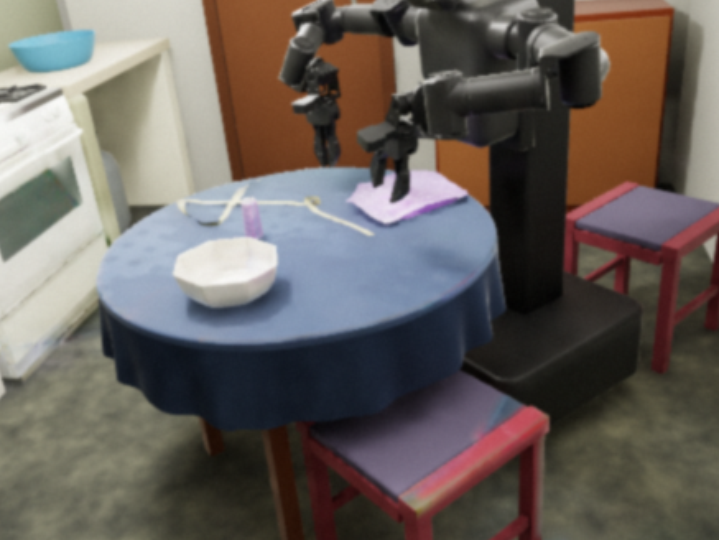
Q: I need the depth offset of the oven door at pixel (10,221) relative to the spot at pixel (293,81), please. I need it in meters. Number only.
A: 0.56
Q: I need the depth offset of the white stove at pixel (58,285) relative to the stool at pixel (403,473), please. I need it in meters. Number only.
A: 1.39
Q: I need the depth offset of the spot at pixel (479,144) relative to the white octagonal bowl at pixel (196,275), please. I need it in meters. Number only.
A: 0.26
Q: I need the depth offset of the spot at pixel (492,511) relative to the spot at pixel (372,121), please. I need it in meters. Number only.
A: -1.95
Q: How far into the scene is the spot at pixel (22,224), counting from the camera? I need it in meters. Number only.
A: 2.66
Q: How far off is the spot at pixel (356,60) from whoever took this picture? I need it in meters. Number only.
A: 3.81
